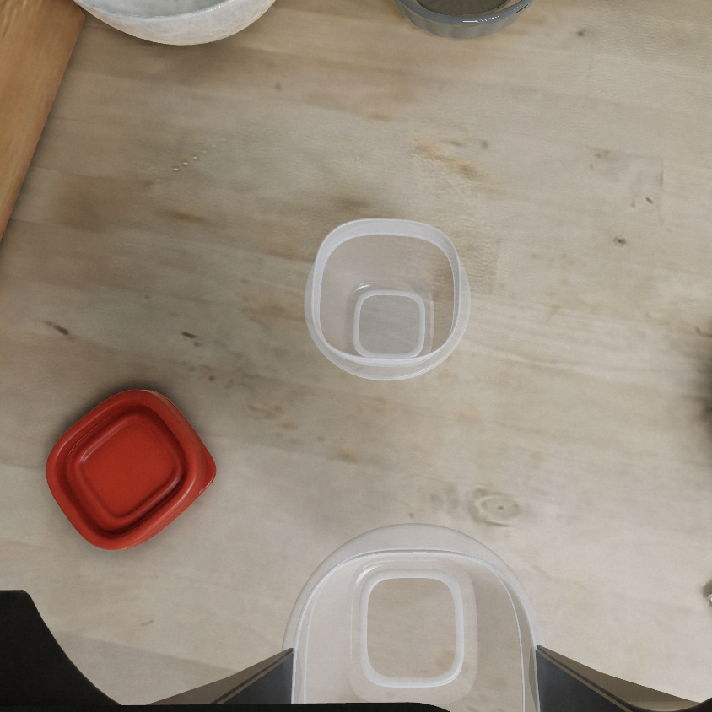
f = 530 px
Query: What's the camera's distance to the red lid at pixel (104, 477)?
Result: 275 millimeters.
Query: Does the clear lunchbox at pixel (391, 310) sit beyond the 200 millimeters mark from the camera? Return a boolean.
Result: True
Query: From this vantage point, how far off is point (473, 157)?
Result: 296 millimeters.
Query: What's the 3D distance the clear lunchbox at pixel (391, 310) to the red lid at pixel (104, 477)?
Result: 164 millimeters.
